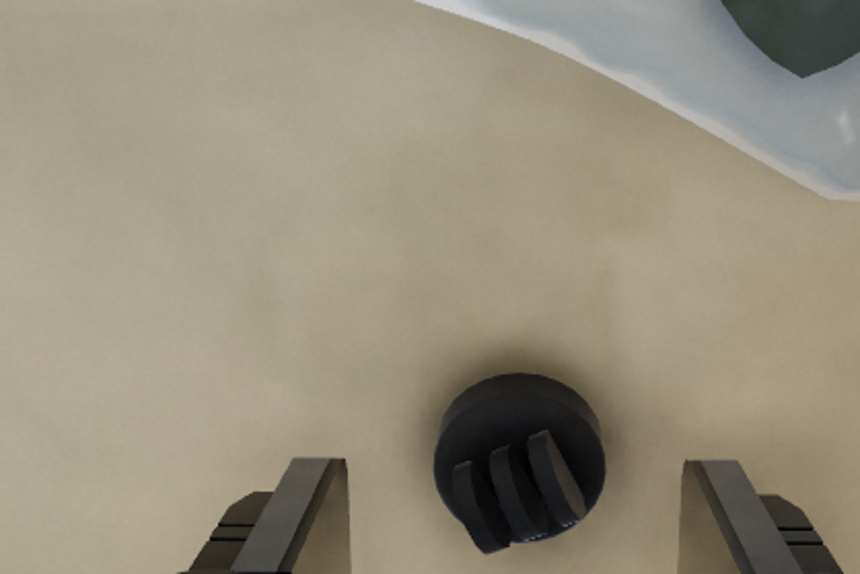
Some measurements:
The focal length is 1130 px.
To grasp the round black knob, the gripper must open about 2.7 cm.
